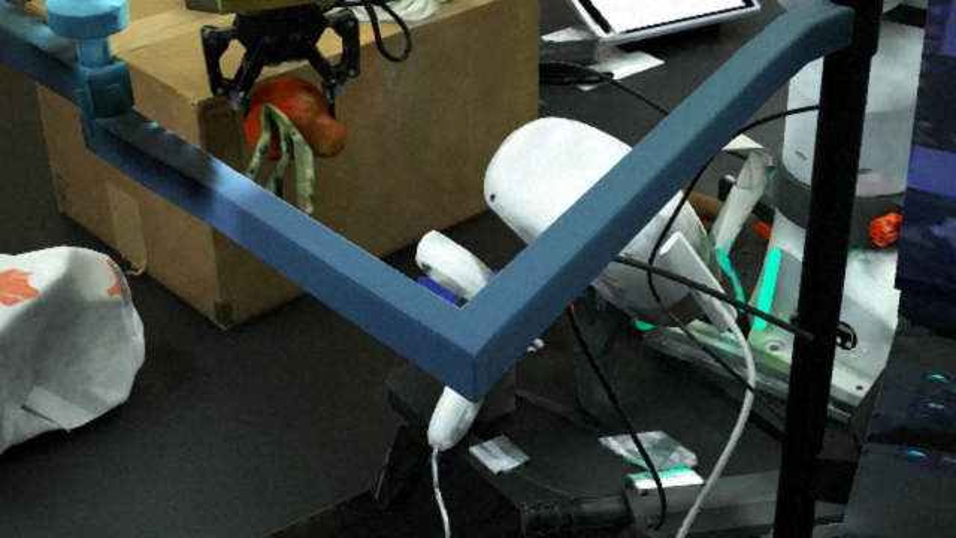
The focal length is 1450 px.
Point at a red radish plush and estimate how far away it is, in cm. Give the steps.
Pixel: (280, 126)
Edge pixels: (246, 117), (329, 158)
Apparent size = √((329 - 246)² + (158 - 117)²) = 93 px
Real size ≈ 8.4 cm
Depth = focal length · real size / apparent size = 1450 · 8.4 / 93 = 131.0 cm
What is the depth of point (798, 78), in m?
1.06
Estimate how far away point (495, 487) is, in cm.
107.1
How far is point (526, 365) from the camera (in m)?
1.20
